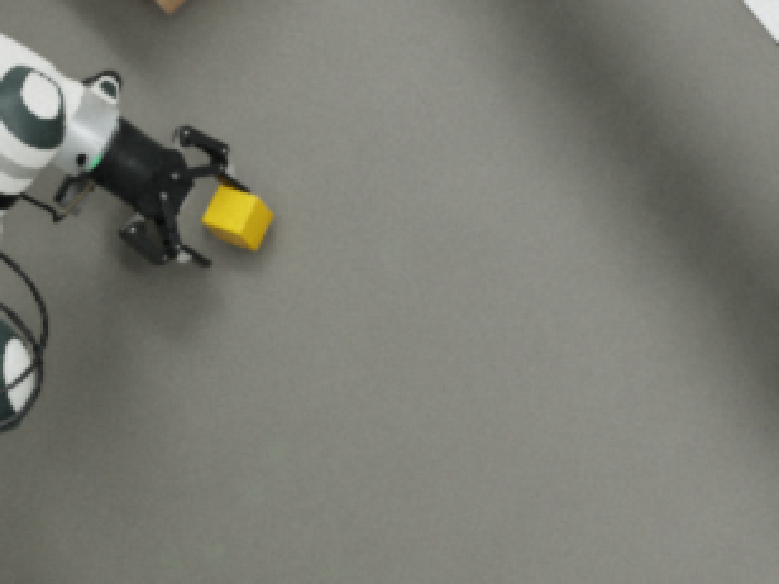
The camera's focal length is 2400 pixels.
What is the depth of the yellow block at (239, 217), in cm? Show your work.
Real span ≈ 6.8 cm
Opposite edges: (210, 203), (265, 231)
Span in the image = √((265 - 210)² + (231 - 203)²) = 62 px
Distance = focal length × real span / span in the image = 2400 × 6.8 / 62 = 263.2 cm
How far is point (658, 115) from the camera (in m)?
2.505
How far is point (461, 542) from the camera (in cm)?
241.4
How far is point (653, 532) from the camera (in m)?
2.336
